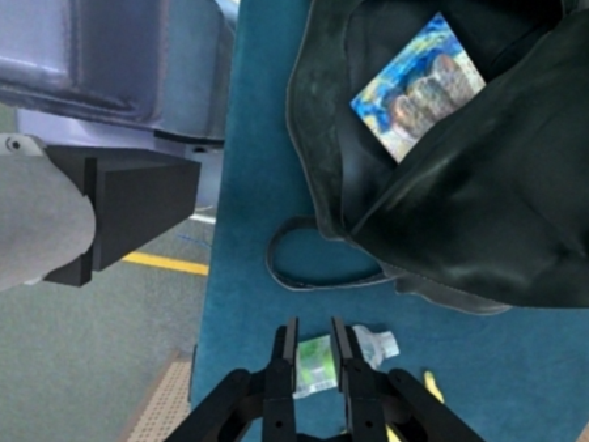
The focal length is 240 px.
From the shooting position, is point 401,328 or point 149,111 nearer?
point 401,328

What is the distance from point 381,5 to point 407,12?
29mm

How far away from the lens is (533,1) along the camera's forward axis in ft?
0.820

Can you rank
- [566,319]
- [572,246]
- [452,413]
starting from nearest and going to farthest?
1. [452,413]
2. [572,246]
3. [566,319]

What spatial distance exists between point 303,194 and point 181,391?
1.133m

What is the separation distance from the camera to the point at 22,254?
9.85 inches

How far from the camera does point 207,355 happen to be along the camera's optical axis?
38.4cm

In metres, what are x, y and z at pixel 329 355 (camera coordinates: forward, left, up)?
(0.331, -0.048, -0.180)

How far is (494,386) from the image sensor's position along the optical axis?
40.6cm

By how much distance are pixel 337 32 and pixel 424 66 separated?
0.333 ft

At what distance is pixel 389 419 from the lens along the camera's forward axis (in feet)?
0.367

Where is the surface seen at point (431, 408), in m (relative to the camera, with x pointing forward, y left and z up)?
(0.097, -0.056, -0.075)

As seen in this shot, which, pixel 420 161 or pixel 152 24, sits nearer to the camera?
pixel 420 161

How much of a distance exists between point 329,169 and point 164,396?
1.219m

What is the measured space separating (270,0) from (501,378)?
0.644 meters

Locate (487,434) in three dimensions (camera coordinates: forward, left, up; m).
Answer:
(0.436, -0.352, -0.388)

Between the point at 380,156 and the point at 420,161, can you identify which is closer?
the point at 420,161

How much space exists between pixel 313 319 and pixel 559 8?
0.472 meters

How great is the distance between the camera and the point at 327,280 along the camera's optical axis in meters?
0.352

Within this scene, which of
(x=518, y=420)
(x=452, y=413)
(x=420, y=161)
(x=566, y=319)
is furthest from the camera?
(x=518, y=420)

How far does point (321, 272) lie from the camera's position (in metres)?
0.348

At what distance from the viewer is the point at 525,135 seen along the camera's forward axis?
181 mm

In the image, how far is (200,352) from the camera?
383 mm
